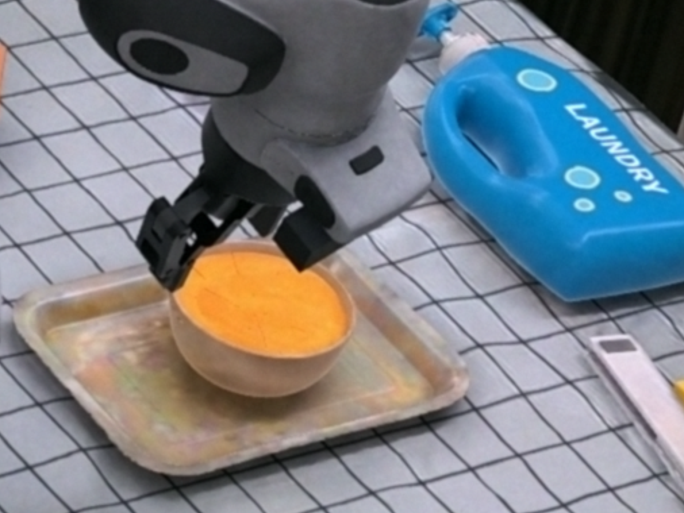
Prompt: please estimate depth for the surface at (484, 30)
Use cm.
Response: 370 cm

Prompt: What distance is the surface at (380, 285) from the camera at (cm)?
Response: 339 cm

Prompt: The blue laundry bottle at (581, 159) closer than 160 cm to the lens? Yes or no?
Response: No

Prompt: From the viewpoint of this shot, is the surface at (445, 405) under 190 cm away? Yes or no?
Response: No

Prompt: Calculate the distance from the surface at (380, 285) to the surface at (120, 123). Use cm.
Response: 23 cm

Prompt: How far is the surface at (120, 123) from where the picture was taken (cm)?
Response: 351 cm

